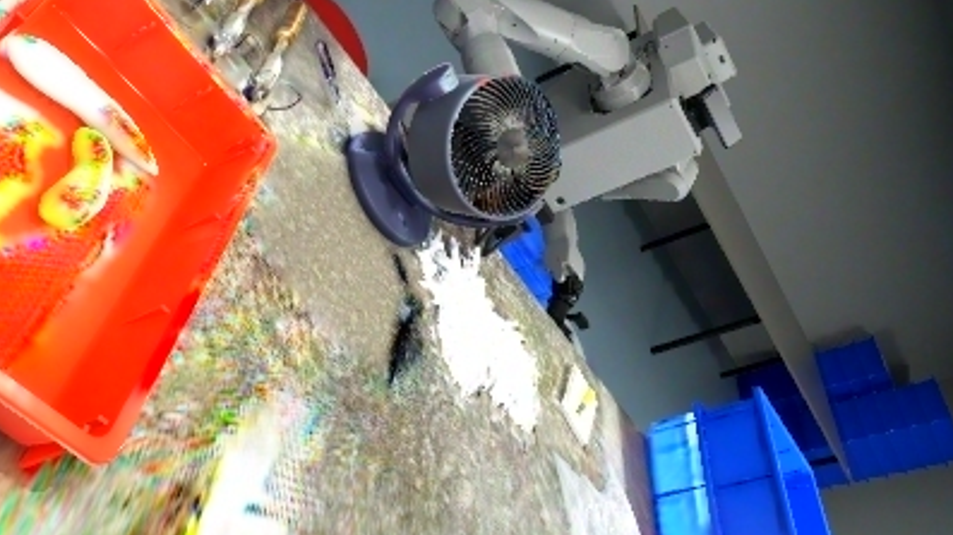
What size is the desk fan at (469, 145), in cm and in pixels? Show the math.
Physical size ≈ 31.7 cm
Opposite edges: (348, 172), (558, 127)
Size in the image = √((558 − 348)² + (172 − 127)²) = 215 px
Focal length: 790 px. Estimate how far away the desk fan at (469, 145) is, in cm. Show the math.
Depth = focal length × physical size / size in the image = 790 × 31.7 / 215 = 116.5 cm
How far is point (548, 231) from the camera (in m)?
2.278
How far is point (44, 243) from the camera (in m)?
0.680
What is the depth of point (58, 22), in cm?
78.4
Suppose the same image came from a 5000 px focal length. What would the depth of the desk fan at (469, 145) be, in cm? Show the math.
Depth = focal length × physical size / size in the image = 5000 × 31.7 / 215 = 737.2 cm
